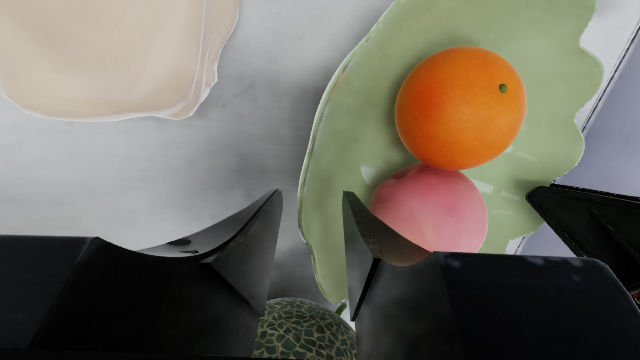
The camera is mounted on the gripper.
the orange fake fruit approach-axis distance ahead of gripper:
0.046 m
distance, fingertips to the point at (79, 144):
0.119 m
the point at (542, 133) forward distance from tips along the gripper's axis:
0.085 m
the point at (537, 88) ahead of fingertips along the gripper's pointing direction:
0.101 m
